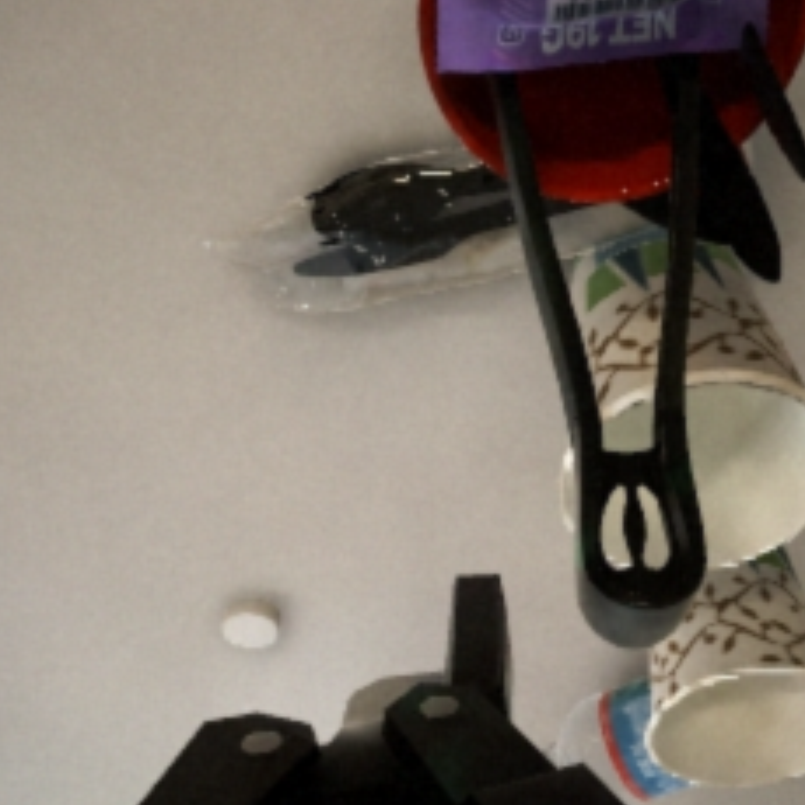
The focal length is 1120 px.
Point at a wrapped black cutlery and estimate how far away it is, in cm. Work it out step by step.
Pixel: (358, 218)
Endpoints: (349, 171), (378, 304)
Size in the image = √((378 − 349)² + (304 − 171)²) = 136 px
Actual size ≈ 4.8 cm
Depth = focal length × actual size / size in the image = 1120 × 4.8 / 136 = 39.5 cm
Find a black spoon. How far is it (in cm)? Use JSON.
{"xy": [761, 253], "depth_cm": 25.2}
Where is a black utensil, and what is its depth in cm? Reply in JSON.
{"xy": [750, 54], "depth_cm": 24.7}
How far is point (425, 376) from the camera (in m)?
0.460
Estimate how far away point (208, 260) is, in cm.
41.6
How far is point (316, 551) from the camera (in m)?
0.536
